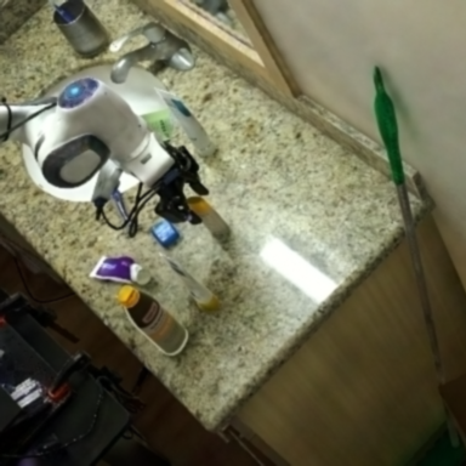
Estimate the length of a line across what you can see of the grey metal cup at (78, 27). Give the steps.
Actual size ~ 8.3 cm
Edge pixels: (65, 38), (95, 15)
Size in pixels = sqrt((95 - 65)**2 + (38 - 15)**2) = 38 px
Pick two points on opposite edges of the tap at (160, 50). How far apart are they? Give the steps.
Actual size ~ 16.0 cm
Edge pixels: (119, 59), (189, 45)
Size in pixels = sqrt((189 - 119)**2 + (59 - 45)**2) = 71 px
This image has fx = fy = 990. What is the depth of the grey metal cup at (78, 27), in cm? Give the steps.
Distance from the camera = focal length * actual size / size in pixels = 990 * 8.3 / 38 = 216.2 cm
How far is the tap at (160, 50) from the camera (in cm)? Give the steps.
Distance from the camera = focal length * actual size / size in pixels = 990 * 16.0 / 71 = 223.1 cm
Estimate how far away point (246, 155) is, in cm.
196.4
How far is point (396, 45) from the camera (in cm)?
135.4
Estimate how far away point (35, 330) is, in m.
2.068
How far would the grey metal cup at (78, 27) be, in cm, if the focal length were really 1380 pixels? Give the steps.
Distance from the camera = focal length * actual size / size in pixels = 1380 * 8.3 / 38 = 301.4 cm
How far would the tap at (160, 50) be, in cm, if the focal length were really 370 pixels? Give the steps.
Distance from the camera = focal length * actual size / size in pixels = 370 * 16.0 / 71 = 83.4 cm
